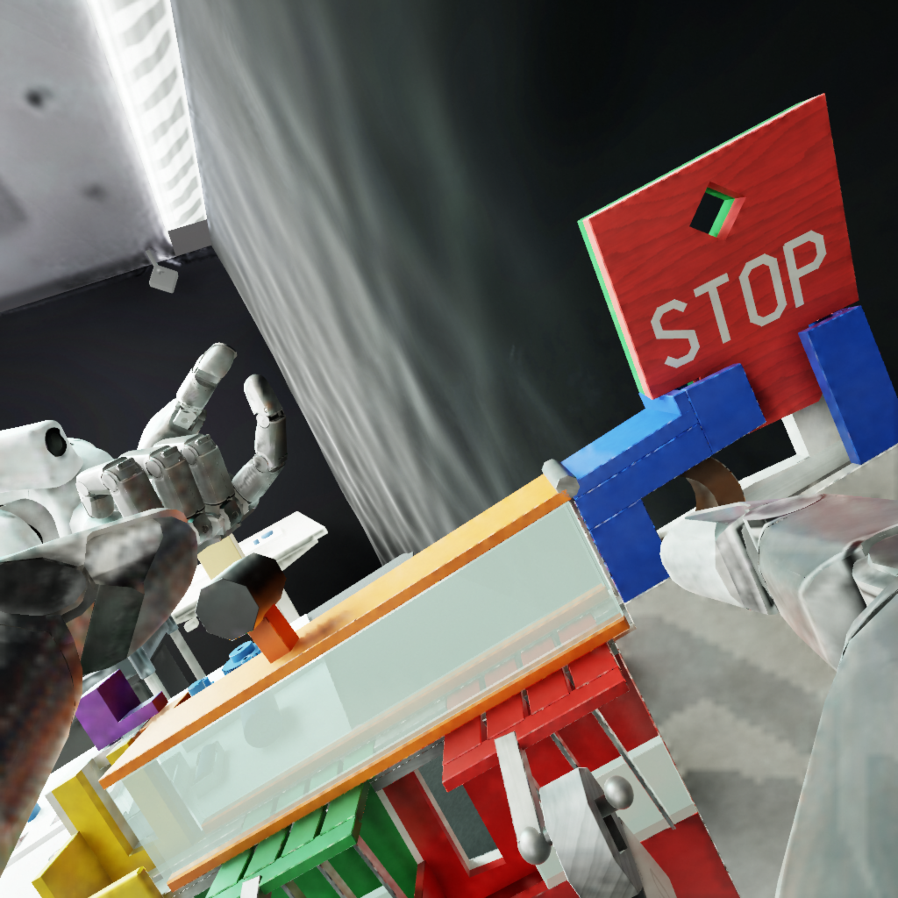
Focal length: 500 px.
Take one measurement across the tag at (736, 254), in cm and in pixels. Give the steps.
Actual size ~ 8.2 cm
Edges: (700, 155), (793, 412)
Size in pixels = sqrt((793 - 700)**2 + (412 - 155)**2) = 273 px
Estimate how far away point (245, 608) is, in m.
0.160
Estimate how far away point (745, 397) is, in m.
0.143
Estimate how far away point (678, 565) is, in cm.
8.2
